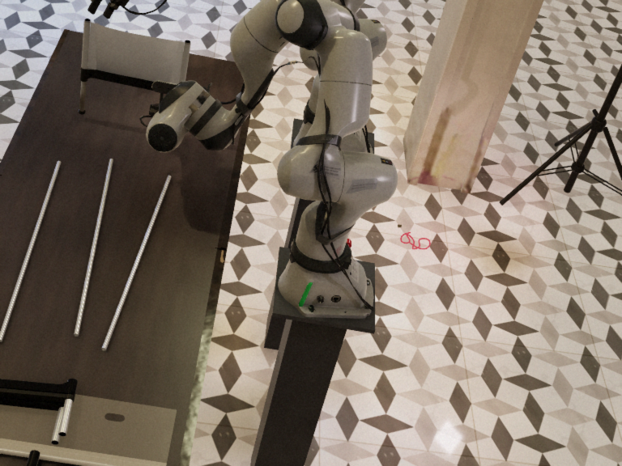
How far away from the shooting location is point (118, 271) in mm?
2165

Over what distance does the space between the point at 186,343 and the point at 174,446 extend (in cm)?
26.6

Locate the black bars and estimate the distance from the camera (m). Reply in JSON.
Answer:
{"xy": [12, 402], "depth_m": 1.828}

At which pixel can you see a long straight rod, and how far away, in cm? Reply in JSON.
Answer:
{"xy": [162, 194], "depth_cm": 238.0}

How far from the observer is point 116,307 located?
208.2cm

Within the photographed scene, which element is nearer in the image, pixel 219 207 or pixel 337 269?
pixel 337 269

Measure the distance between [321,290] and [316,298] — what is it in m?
0.027

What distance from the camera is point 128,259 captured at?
2.200 metres

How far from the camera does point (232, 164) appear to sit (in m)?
2.541

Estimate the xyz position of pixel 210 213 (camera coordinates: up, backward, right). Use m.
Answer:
(0.049, -2.377, -0.248)

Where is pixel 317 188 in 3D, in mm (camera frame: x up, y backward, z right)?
(92, -1965, 12)

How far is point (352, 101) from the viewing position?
195.4 cm

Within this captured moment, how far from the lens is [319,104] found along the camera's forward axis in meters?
1.983

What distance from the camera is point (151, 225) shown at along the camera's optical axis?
7.509 ft

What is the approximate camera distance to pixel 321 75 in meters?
1.983

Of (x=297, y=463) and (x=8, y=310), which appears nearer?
(x=8, y=310)

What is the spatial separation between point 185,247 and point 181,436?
1.778 feet

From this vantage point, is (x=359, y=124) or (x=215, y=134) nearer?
(x=359, y=124)

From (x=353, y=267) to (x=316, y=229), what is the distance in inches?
7.26
